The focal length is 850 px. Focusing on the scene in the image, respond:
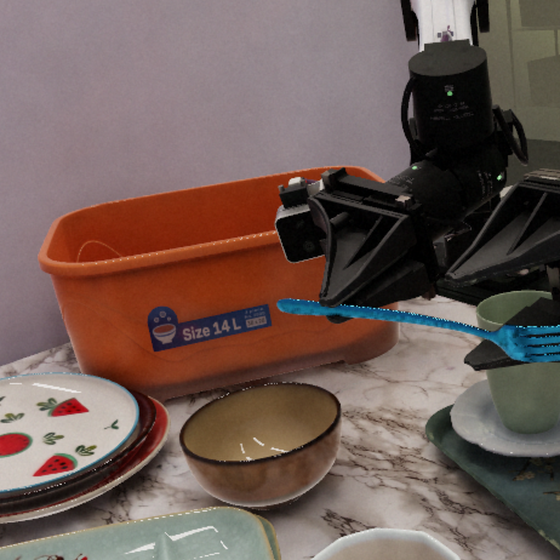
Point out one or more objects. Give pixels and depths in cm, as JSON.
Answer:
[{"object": "white plate", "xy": [28, 421], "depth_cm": 83.7}, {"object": "brown bowl", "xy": [270, 424], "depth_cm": 76.6}, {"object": "blue fork", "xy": [516, 344], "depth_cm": 45.0}]

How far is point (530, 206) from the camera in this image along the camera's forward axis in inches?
19.49

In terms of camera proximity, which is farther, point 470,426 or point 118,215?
point 118,215

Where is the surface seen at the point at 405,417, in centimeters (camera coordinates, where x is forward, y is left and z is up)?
(80.0, -12.0, -13.0)

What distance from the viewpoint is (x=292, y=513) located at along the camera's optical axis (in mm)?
689

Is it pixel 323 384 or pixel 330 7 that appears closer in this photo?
pixel 323 384

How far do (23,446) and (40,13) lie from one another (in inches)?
22.15

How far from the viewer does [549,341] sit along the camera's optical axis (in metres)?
0.441

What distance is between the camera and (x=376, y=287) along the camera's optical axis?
0.552m

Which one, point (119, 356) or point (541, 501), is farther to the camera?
point (119, 356)

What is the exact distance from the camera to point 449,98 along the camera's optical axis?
576 mm

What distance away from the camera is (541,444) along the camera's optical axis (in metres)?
0.679

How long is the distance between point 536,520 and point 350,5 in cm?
94.5

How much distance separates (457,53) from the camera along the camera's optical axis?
59.2cm

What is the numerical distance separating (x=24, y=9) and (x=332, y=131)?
1.617ft

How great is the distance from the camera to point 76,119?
1.135 meters

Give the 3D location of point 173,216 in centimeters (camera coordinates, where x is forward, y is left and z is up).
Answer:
(110.5, 13.2, 8.2)

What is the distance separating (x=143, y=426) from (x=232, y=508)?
182mm
